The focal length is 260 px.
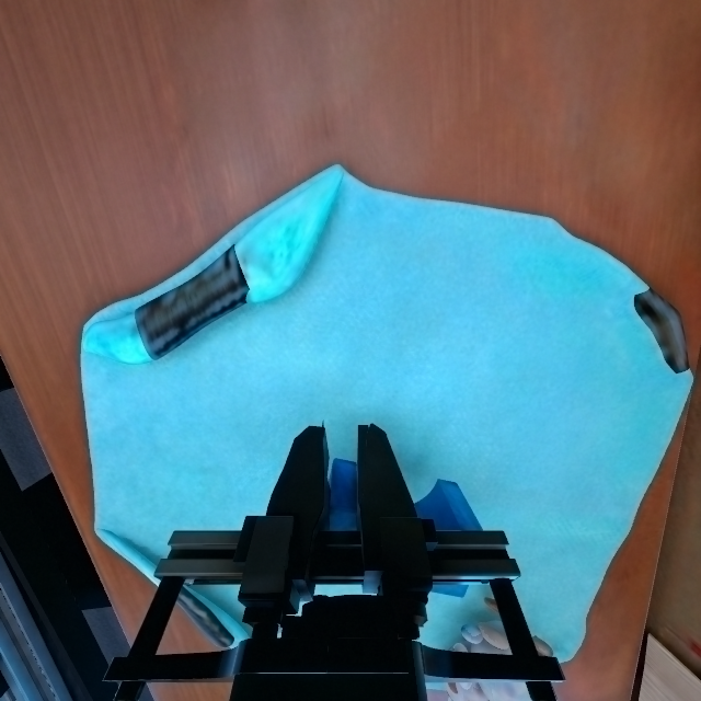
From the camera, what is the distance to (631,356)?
0.415ft

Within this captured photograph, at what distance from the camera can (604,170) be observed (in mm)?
110

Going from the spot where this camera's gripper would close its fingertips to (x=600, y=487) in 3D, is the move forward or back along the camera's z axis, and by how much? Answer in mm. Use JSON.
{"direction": "forward", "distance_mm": 34}

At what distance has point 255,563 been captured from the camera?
0.214 ft

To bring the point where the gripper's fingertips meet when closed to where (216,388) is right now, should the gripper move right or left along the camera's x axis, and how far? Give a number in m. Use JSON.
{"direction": "left", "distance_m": 0.061}

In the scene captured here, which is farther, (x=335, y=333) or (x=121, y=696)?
(x=335, y=333)

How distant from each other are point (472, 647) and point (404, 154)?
265mm

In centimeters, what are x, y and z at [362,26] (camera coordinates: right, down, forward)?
(0.4, -11.9, 9.7)

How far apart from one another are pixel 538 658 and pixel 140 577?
0.203 metres

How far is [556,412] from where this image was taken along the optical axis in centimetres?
13.3

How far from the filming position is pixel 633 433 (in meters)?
0.137

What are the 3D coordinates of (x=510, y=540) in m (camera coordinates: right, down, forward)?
(0.093, 0.110, 0.152)

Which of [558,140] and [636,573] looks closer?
[558,140]

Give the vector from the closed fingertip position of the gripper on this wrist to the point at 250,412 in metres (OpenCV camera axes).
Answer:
(-0.046, -0.005, 0.018)

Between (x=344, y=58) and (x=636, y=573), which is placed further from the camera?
(x=636, y=573)

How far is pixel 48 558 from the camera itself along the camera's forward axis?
21.1 centimetres

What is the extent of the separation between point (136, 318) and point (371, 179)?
11.4cm

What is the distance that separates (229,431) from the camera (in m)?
0.131

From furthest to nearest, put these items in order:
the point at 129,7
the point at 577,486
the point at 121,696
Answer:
1. the point at 577,486
2. the point at 129,7
3. the point at 121,696

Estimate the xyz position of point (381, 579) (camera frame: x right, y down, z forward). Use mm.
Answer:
(8, 59, 67)

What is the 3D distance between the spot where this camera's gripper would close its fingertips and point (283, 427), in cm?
3.7

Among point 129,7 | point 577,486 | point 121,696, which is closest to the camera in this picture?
point 121,696

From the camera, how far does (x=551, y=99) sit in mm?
103

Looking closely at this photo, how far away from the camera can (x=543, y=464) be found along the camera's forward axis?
14.0 centimetres

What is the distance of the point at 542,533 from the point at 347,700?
171 millimetres

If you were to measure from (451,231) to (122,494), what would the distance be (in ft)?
0.685

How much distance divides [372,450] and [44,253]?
6.31 inches
